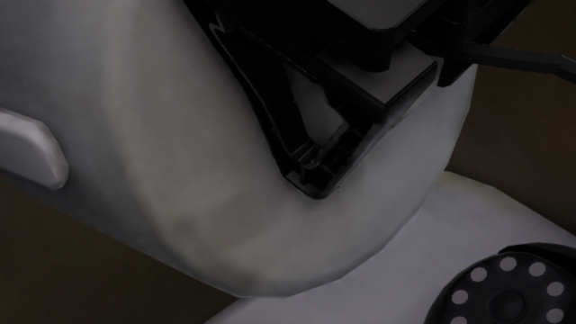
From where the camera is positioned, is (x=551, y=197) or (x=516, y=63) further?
(x=551, y=197)

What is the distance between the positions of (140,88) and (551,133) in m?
0.582

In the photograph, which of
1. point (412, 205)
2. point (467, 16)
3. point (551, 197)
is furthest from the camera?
point (551, 197)

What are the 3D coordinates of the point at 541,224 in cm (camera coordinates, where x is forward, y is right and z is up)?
(103.5, 13.5, -3.3)

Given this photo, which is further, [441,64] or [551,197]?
[551,197]

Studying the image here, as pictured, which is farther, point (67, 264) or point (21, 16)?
point (67, 264)

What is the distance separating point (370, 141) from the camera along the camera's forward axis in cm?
43.0

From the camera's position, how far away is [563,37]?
0.975m

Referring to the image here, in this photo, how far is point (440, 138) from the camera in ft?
1.741

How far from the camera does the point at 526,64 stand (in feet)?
1.531

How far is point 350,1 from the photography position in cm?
39.0

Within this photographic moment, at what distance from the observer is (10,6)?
1.572 ft

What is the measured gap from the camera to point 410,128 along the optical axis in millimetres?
518

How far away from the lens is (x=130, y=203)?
1.560 feet

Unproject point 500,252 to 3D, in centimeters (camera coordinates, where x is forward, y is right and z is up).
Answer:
(90.4, 9.9, -4.2)

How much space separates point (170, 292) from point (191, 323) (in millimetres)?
31

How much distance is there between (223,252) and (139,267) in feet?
1.697

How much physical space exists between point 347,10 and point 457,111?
0.492ft

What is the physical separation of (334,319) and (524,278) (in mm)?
146

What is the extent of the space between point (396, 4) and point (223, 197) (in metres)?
0.105

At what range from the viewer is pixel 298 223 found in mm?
499

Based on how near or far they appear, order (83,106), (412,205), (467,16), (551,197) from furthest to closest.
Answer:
1. (551,197)
2. (412,205)
3. (83,106)
4. (467,16)

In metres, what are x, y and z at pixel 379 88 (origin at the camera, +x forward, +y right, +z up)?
(0.413, 0.019, 0.016)
